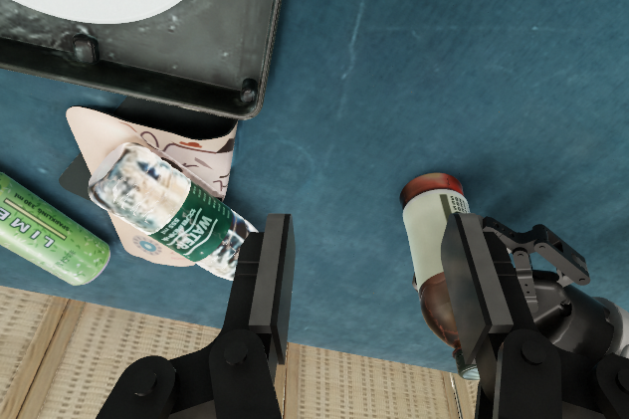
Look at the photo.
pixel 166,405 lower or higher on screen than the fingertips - lower
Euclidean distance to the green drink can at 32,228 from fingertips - 41 centimetres
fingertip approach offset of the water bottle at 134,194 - 17 centimetres
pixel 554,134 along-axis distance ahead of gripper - 24 centimetres
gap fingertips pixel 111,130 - 34 centimetres
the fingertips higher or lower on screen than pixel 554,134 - lower
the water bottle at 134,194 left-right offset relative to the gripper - 18 centimetres left
